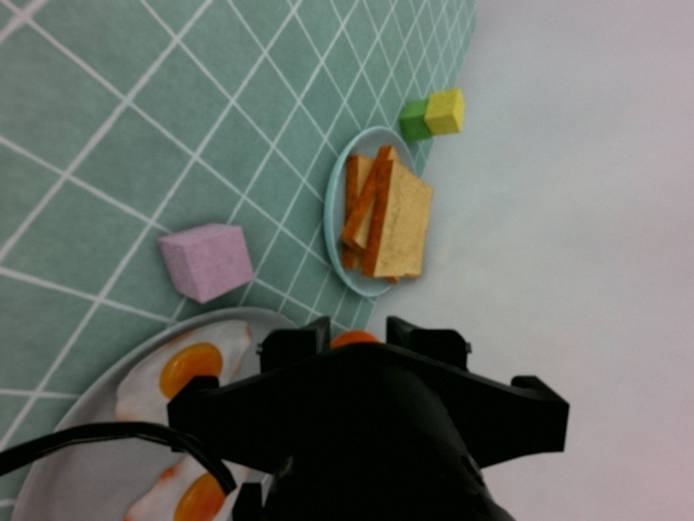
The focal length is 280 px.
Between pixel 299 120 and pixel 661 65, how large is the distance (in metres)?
0.441

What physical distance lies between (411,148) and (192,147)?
0.302m

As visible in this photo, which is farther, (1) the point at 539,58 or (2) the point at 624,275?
(1) the point at 539,58

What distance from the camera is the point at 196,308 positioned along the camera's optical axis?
0.186 meters

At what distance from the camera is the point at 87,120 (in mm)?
133

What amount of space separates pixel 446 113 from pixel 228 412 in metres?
0.345

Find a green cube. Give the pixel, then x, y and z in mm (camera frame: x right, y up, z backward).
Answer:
(413, 120), at (81, 172, -346)

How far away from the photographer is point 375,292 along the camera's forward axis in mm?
325

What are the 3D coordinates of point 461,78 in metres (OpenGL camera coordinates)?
(0.202, 0.322, -0.499)

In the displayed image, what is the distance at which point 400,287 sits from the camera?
374 millimetres

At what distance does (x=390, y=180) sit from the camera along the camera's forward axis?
263mm

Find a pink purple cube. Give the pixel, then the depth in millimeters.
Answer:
[193, 275], 147 millimeters

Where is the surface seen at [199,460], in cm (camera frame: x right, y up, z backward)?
(-3.6, -4.9, -7.0)

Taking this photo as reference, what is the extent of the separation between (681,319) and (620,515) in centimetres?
15.9

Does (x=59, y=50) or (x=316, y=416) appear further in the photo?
(x=59, y=50)

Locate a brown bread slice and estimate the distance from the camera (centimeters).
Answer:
(408, 222), 30.7 centimeters

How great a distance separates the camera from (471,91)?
47.2cm

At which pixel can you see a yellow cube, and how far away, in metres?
(451, 117), 0.318 metres

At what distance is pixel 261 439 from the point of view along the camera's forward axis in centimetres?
10.8

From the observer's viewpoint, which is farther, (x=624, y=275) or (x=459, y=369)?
(x=624, y=275)

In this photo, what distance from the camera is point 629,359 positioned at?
238 mm
